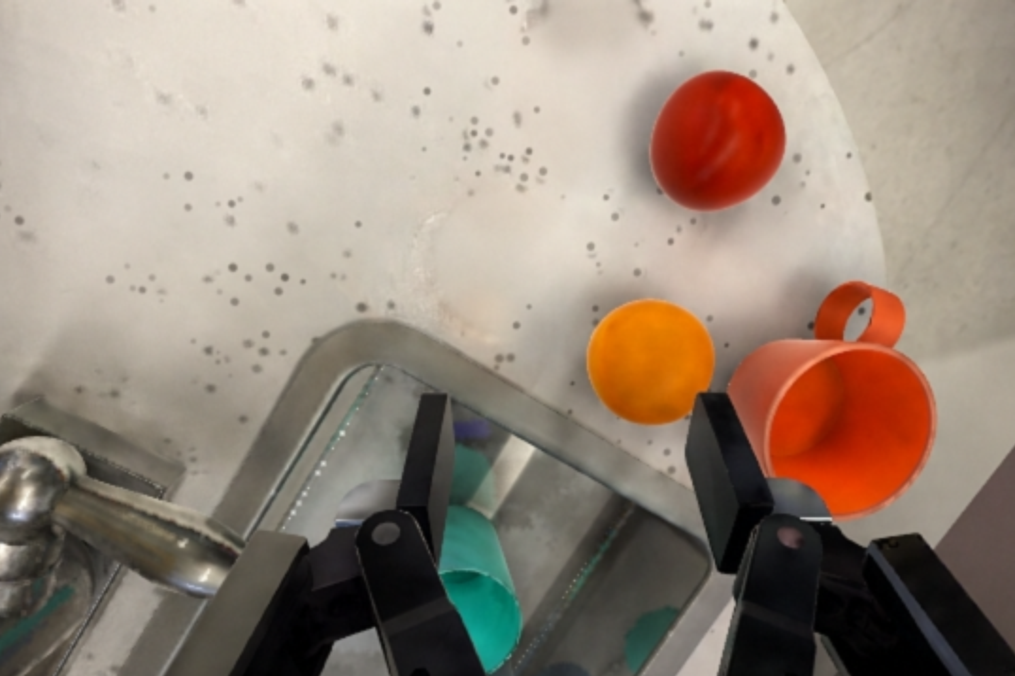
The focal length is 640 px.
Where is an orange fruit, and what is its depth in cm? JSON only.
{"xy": [638, 386], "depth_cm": 19.2}
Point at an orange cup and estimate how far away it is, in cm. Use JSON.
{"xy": [859, 397], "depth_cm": 23.0}
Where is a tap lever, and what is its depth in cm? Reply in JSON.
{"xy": [12, 518], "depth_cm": 16.0}
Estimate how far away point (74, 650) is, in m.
0.21
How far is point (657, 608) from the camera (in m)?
0.26
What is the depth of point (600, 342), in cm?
19.9
